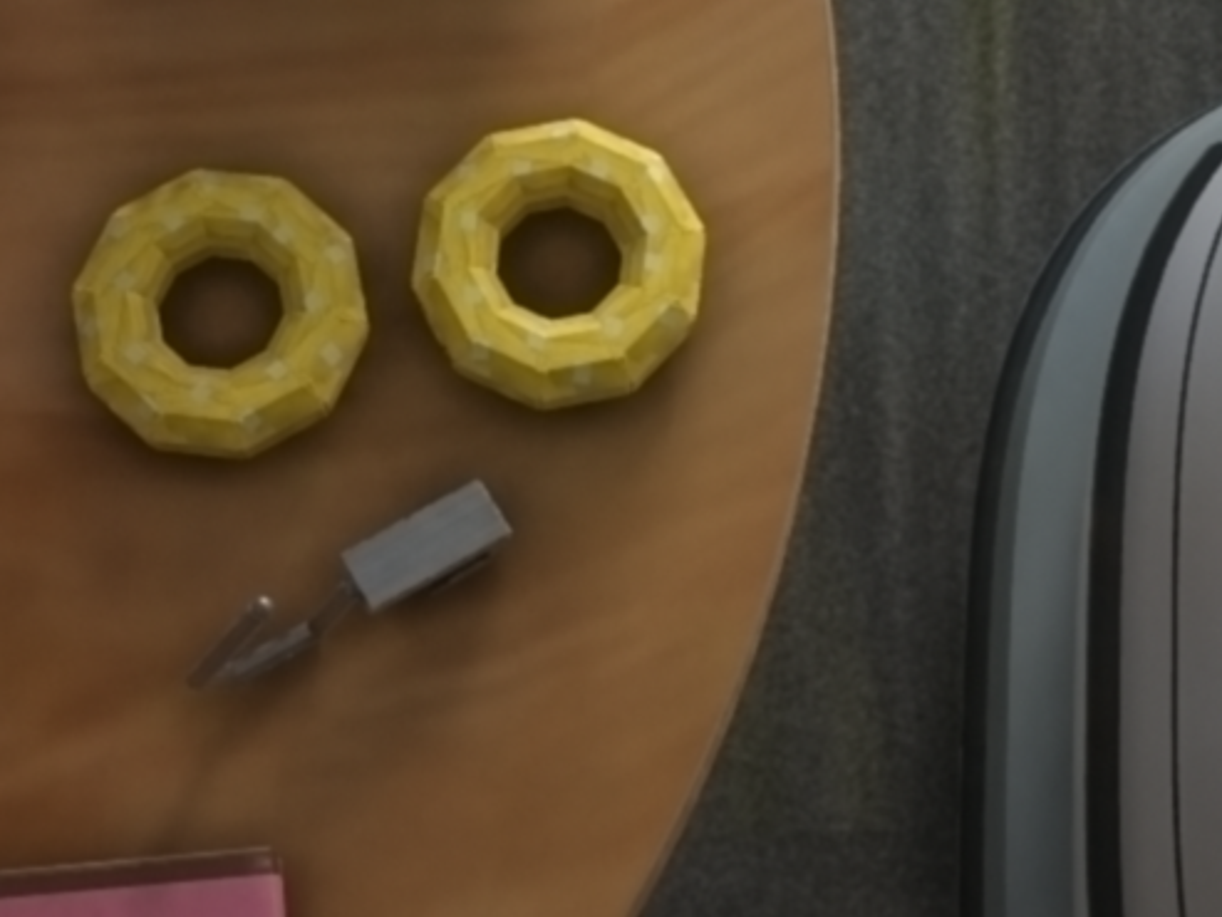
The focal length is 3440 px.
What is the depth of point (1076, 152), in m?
1.483
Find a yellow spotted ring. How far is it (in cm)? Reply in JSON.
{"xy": [261, 216], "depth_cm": 65.3}
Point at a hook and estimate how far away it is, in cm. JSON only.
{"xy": [392, 568], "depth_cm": 62.3}
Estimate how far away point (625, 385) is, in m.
0.642
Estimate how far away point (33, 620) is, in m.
0.639
